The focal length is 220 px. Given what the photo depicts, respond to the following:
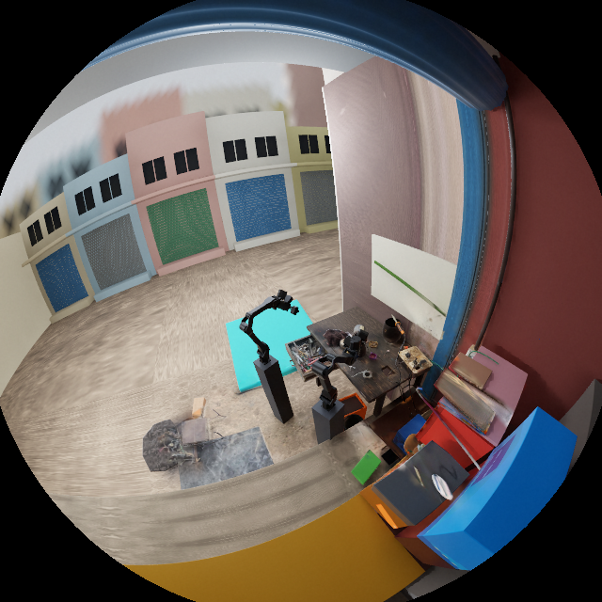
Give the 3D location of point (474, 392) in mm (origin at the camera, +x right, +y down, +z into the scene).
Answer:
(659, 348, 599)

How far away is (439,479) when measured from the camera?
1.472 feet

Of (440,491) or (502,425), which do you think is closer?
(440,491)

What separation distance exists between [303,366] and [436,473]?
122.2 cm

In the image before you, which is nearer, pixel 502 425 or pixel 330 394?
pixel 502 425

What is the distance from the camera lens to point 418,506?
1.330 ft

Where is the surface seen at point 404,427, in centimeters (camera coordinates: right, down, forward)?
(62.7, 76.3, 107.0)

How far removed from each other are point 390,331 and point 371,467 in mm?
956

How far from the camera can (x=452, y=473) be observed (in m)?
0.458

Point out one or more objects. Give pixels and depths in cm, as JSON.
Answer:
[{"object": "dark grey box", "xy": [434, 485], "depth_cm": 44.8}, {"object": "green block", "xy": [366, 461], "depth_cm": 105.1}, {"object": "flat brown box", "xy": [474, 373], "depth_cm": 66.2}, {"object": "pinkish flat box", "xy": [509, 392], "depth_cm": 53.4}, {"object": "beige electrical box", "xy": [417, 352], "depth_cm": 135.9}]

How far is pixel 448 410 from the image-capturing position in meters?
0.586

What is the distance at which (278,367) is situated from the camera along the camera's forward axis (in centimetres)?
161.5

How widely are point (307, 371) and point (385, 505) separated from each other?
1078 mm

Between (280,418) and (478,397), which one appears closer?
(478,397)

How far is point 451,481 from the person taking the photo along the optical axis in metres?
0.436

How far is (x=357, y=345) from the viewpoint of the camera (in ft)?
3.811

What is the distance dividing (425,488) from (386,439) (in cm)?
77.9

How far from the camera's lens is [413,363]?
1.277 metres
